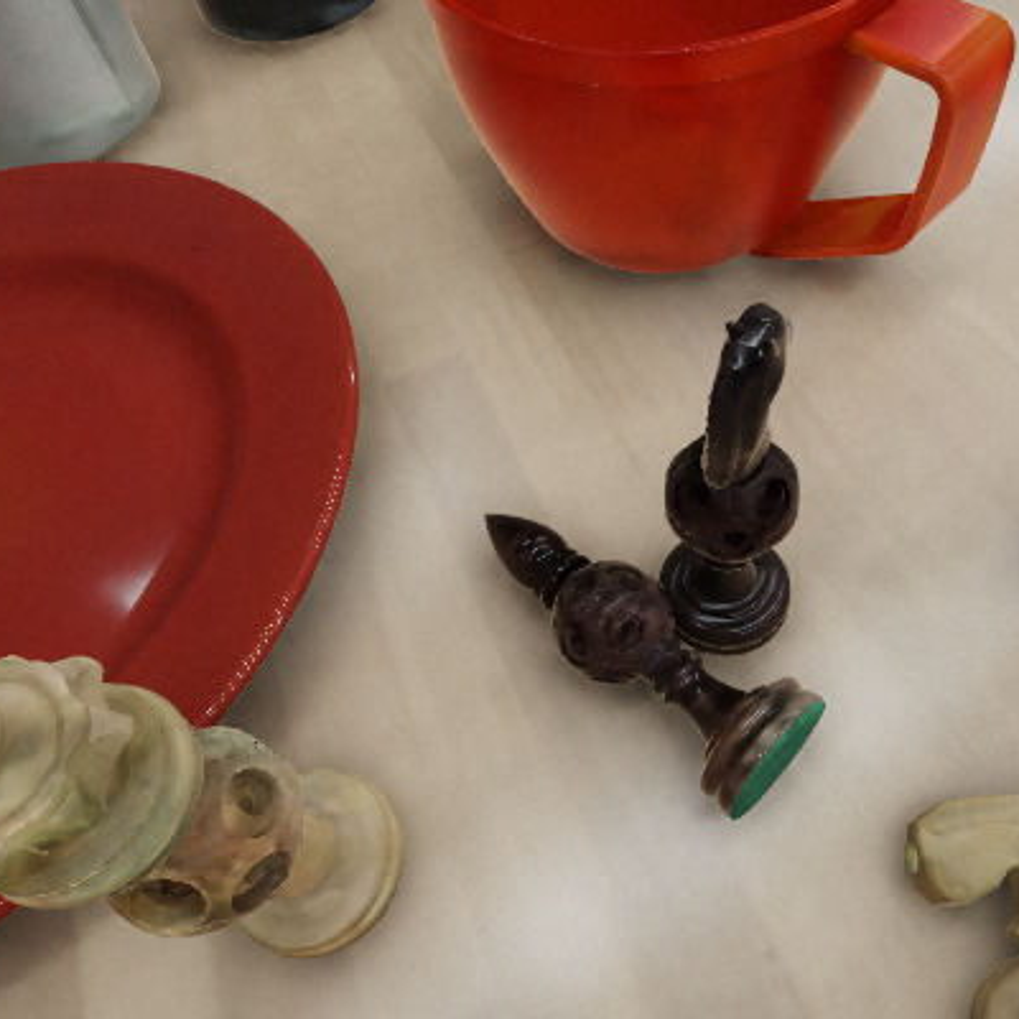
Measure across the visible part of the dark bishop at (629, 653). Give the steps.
True span ~ 7.8 cm
Endpoints: (499, 560), (788, 766)
Span in pixels = sqrt((788 - 499)**2 + (766 - 560)**2) = 355 px
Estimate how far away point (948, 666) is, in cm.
18.3
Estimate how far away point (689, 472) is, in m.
0.149
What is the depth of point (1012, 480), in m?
0.205
